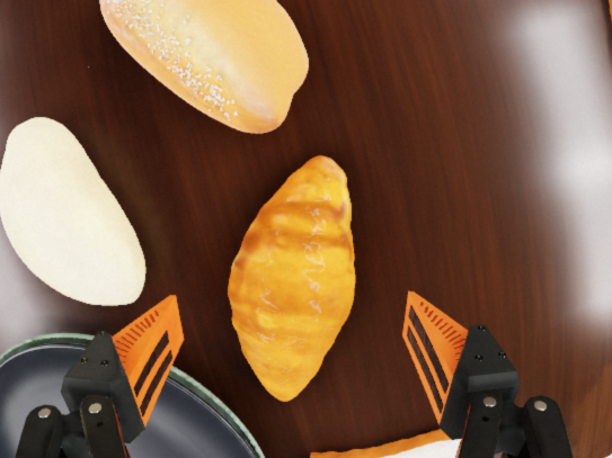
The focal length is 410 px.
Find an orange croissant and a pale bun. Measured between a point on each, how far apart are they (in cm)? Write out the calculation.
Orange croissant: at (311, 278), depth: about 20.0 cm
Pale bun: at (52, 172), depth: about 18.8 cm
Difference across the image: about 14.6 cm
Depth difference = 20.0 - 18.8 = 1.2 cm
Straight-line distance = sqrt(difference across the image^2 + depth difference^2) = sqrt(14.6^2 + 1.2^2) = 14.6 cm
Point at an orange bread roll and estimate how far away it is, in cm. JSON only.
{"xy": [210, 3], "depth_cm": 15.5}
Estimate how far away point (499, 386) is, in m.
0.13
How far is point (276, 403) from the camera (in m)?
0.27
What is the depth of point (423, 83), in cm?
22.3
